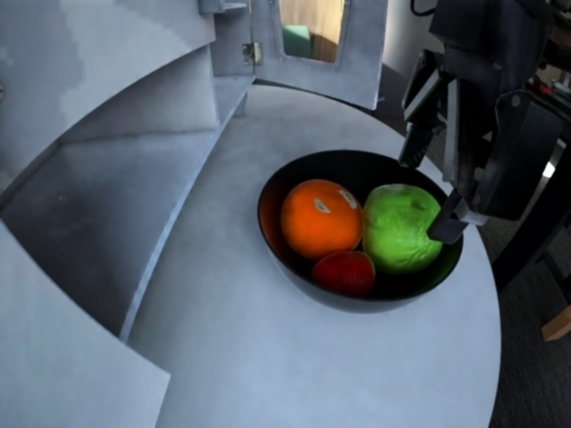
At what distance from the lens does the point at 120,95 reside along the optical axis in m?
0.253

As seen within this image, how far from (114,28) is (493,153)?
0.589 feet

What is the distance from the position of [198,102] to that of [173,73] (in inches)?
1.69

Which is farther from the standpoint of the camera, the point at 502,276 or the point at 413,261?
the point at 502,276

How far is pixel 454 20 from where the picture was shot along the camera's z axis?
93 millimetres

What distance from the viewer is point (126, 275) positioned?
146mm

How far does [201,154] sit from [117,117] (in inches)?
5.73

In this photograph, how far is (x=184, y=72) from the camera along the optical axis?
0.778 feet

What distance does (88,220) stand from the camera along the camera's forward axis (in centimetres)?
18.2

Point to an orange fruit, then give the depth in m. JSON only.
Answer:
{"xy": [314, 220], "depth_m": 0.200}

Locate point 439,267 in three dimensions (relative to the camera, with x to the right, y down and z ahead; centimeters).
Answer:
(12.5, 4.3, 19.0)

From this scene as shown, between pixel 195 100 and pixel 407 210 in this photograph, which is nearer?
pixel 407 210

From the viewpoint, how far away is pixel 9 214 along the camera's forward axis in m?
0.191

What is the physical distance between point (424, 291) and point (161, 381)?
15.6 cm

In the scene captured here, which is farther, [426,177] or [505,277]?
[505,277]

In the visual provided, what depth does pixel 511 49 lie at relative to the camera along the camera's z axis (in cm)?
7.8

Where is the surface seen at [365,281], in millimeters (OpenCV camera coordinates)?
(57, 49, 181)

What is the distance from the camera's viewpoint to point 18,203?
20.4 cm
